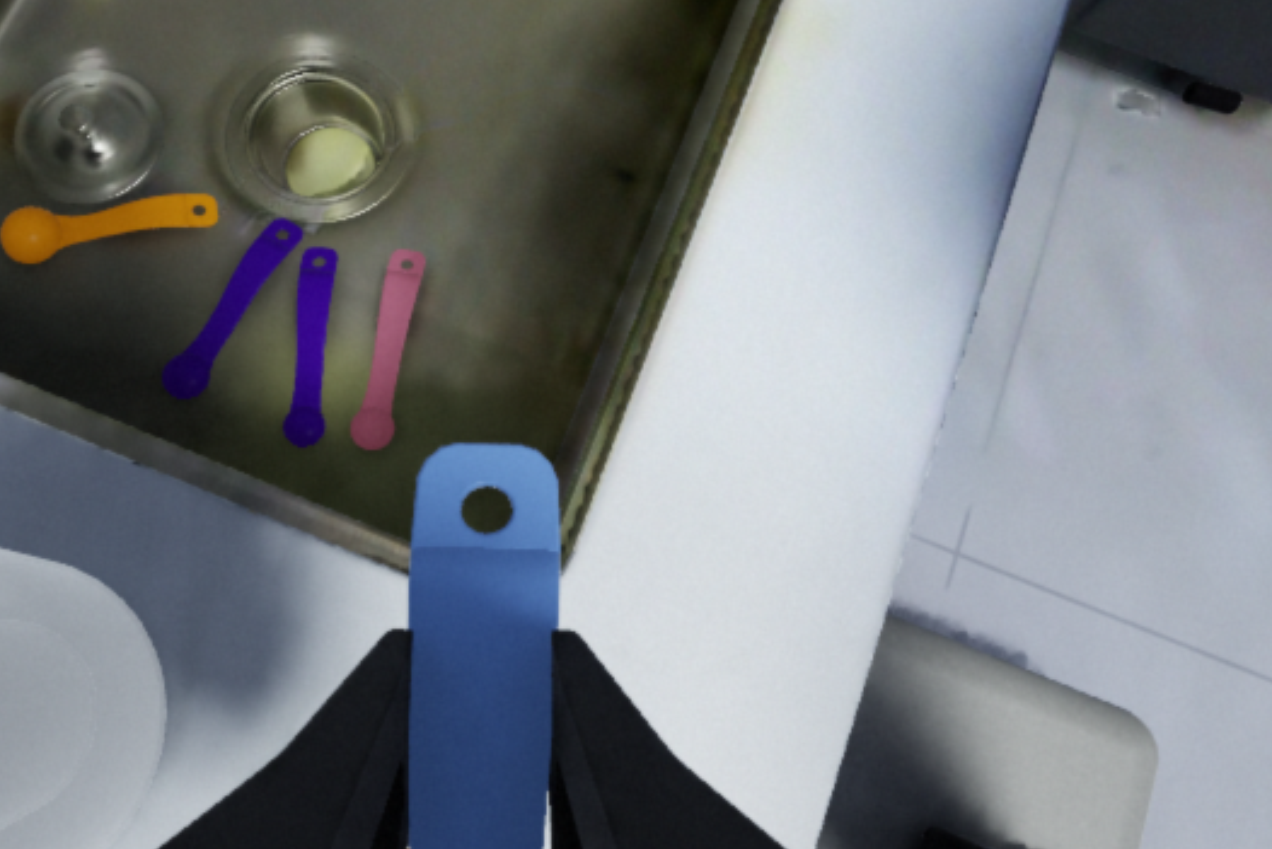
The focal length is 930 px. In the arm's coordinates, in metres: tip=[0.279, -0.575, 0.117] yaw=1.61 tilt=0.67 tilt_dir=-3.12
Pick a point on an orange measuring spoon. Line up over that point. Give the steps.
Orange measuring spoon: at (32, 226)
Spot straight below the gripper: (478, 637)
Gap right in the picture ≈ -0.227 m
Gap up in the picture ≈ 0.192 m
Picture right, in the arm's axes = (cos(yaw), sin(yaw)) = (cos(1.61), sin(1.61)) = (-0.039, 0.999)
Picture up, in the arm's axes = (-sin(yaw), cos(yaw)) = (-0.999, -0.039)
Move = gap right · picture right + gap up · picture up = -0.227 · (-0.039, 0.999) + 0.192 · (-0.999, -0.039) = (-0.183, -0.234) m
New position = tip + move = (0.279, -0.575) + (-0.183, -0.234) = (0.096, -0.809) m
Distance to move = √((-0.183)² + (-0.234)²) = 0.297 m
Already lined up (within 0.02 m)? 0.297 ≥ 0.02, so no
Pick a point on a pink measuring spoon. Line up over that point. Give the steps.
Pink measuring spoon: at (376, 405)
Spot straight below the gripper: (478, 637)
Gap right in the picture ≈ -0.053 m
Gap up in the picture ≈ 0.106 m
Picture right, in the arm's axes = (cos(yaw), sin(yaw)) = (cos(1.61), sin(1.61)) = (-0.039, 0.999)
Picture up, in the arm's axes = (-sin(yaw), cos(yaw)) = (-0.999, -0.039)
Move = gap right · picture right + gap up · picture up = -0.053 · (-0.039, 0.999) + 0.106 · (-0.999, -0.039) = (-0.104, -0.057) m
New position = tip + move = (0.279, -0.575) + (-0.104, -0.057) = (0.175, -0.632) m
Distance to move = √((-0.104)² + (-0.057)²) = 0.119 m
Already lined up (within 0.02 m)? 0.119 ≥ 0.02, so no
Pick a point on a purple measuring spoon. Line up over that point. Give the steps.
Purple measuring spoon: at (187, 373)
Spot straight below the gripper: (478, 637)
Gap right in the picture ≈ -0.145 m
Gap up in the picture ≈ 0.119 m
Picture right, in the arm's axes = (cos(yaw), sin(yaw)) = (cos(1.61), sin(1.61)) = (-0.039, 0.999)
Picture up, in the arm's axes = (-sin(yaw), cos(yaw)) = (-0.999, -0.039)
Move = gap right · picture right + gap up · picture up = -0.145 · (-0.039, 0.999) + 0.119 · (-0.999, -0.039) = (-0.113, -0.149) m
New position = tip + move = (0.279, -0.575) + (-0.113, -0.149) = (0.166, -0.724) m
Distance to move = √((-0.113)² + (-0.149)²) = 0.187 m
Already lined up (within 0.02 m)? 0.187 ≥ 0.02, so no
